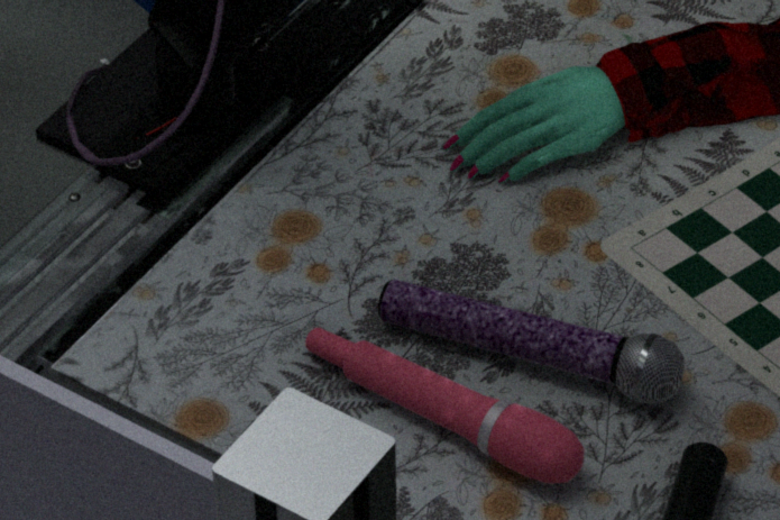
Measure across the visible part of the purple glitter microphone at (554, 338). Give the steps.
Actual size ≈ 24.5 cm
Edge pixels: (385, 285), (682, 378)
Apparent size = √((682 − 385)² + (378 − 285)²) = 311 px
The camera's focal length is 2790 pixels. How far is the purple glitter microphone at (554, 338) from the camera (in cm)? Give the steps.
Distance = focal length × actual size ÷ apparent size = 2790 × 24.5 ÷ 311 = 219.8 cm
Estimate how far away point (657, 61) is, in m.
2.311
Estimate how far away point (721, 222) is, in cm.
225.3
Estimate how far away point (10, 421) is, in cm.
90.3
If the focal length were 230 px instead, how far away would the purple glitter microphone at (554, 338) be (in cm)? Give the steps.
Distance = focal length × actual size ÷ apparent size = 230 × 24.5 ÷ 311 = 18.1 cm
